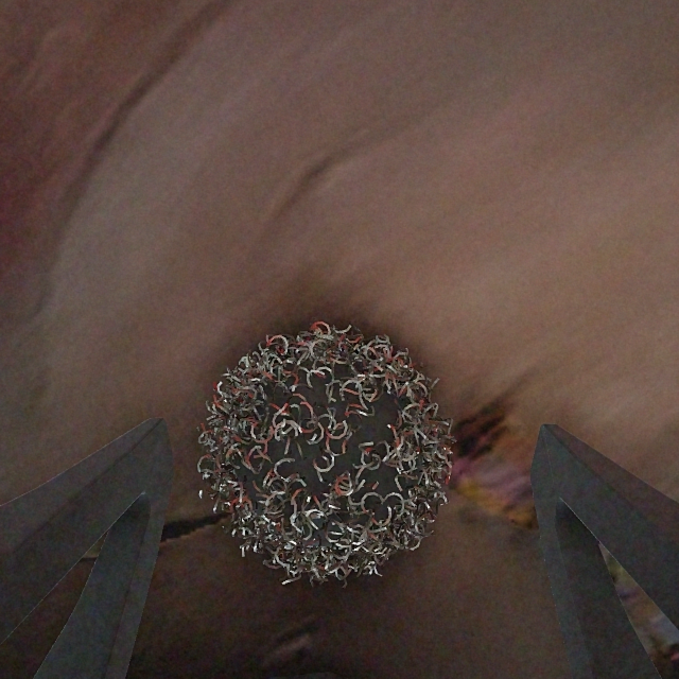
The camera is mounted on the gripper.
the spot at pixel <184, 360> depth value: 14.6 cm
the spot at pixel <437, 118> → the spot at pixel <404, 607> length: 12.0 cm
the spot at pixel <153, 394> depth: 14.6 cm
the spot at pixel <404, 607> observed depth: 14.7 cm
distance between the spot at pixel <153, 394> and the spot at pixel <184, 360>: 1.2 cm
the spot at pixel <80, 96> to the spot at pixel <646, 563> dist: 15.3 cm
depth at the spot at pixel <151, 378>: 14.6 cm
